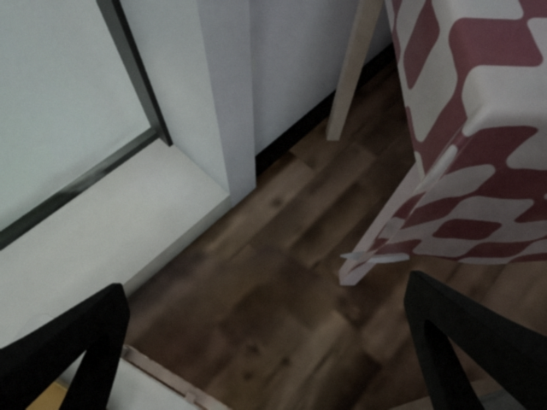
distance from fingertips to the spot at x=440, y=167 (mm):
276
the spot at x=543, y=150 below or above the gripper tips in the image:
above
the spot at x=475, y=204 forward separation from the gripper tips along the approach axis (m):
0.319
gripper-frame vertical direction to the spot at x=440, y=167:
down
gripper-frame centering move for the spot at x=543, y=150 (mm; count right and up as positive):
(+280, -51)
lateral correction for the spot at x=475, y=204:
right
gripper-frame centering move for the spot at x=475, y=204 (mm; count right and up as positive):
(+275, -153)
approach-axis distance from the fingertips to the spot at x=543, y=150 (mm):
251
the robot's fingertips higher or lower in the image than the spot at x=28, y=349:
higher
